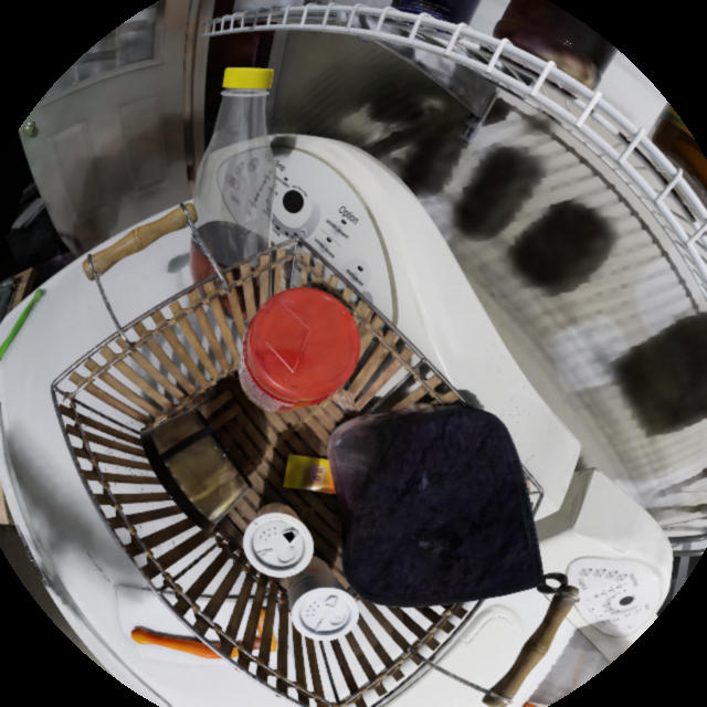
Prompt: How far back from the lens is the spot at pixel 355,565 (millimetres)?
Response: 184

Prompt: How far back from the lens is the brown basket near 238,422 (millimetres)?
Response: 241

Prompt: How far back from the lens is the black pot holder near 454,506 (millimetres)?
Response: 184

Prompt: How far back from the lens is the small mesh coffee filter near 180,442 (millimetres)?
Response: 146

Prompt: How far back from the lens is the spot at pixel 213,421 (millimetres)?
Response: 229

Prompt: How far back from the lens is the small shaker near 293,542 (millimetres)?
Response: 132

Prompt: What's the camera depth reading for the spot at pixel 637,451 (millimetres)?
Response: 355

